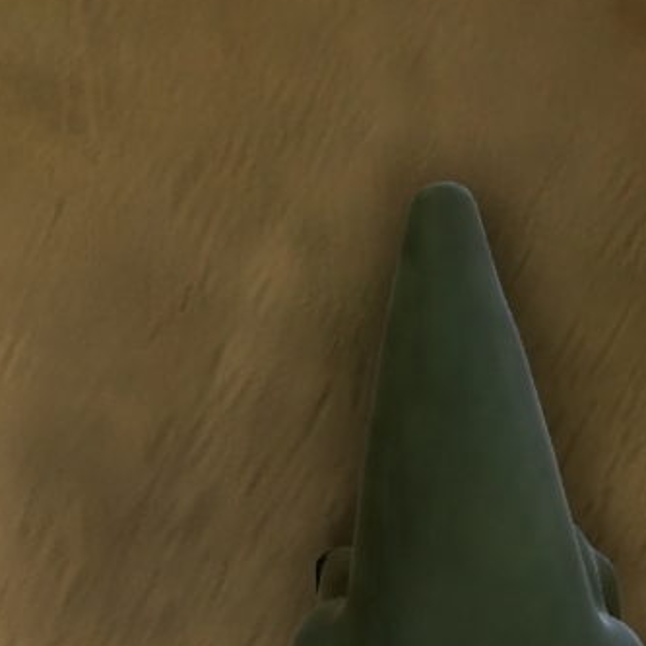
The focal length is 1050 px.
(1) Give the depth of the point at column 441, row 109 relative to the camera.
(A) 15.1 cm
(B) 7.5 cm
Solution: (A)
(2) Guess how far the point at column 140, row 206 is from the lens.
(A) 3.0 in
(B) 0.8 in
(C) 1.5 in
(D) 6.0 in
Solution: (D)
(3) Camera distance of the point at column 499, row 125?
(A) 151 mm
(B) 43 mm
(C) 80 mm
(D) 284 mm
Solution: (A)
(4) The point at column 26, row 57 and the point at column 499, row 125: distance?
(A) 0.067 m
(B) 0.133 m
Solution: (A)
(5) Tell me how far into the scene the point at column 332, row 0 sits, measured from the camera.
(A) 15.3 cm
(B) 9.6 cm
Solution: (A)
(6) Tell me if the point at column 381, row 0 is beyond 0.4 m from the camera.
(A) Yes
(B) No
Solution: (B)
